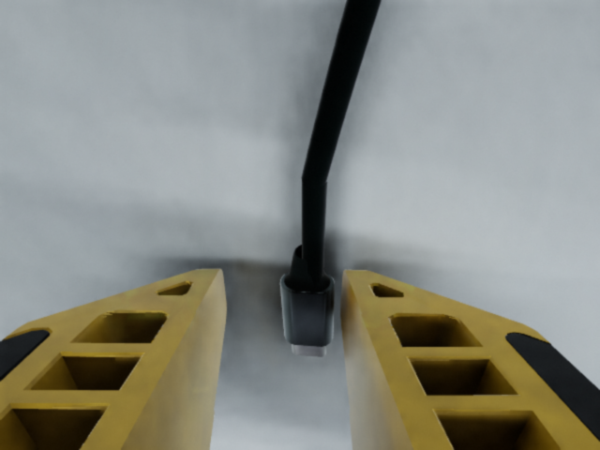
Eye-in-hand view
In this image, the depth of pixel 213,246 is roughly 4 in.
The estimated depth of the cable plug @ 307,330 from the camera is 4 in.
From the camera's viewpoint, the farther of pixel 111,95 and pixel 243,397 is pixel 243,397.
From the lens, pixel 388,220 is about 4 in away.
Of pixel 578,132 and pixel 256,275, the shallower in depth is pixel 578,132.
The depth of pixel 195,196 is 4 in.
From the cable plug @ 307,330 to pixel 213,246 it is 1 in.
